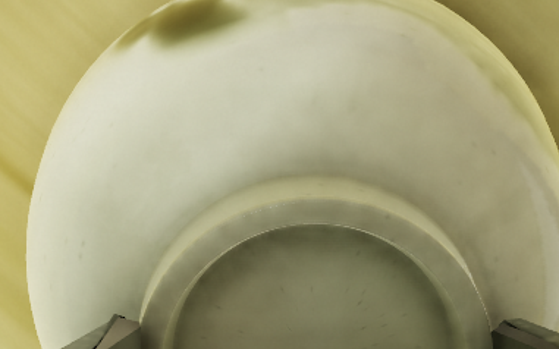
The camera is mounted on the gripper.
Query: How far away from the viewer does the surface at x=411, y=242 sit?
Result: 11.2 cm.
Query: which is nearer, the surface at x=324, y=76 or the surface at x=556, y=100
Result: The surface at x=324, y=76.
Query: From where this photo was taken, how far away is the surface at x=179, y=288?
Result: 11.4 cm.
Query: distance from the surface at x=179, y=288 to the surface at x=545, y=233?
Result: 6.2 cm.
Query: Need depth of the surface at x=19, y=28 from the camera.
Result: 18.4 cm.
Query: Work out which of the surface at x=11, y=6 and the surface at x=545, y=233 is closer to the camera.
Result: The surface at x=545, y=233.
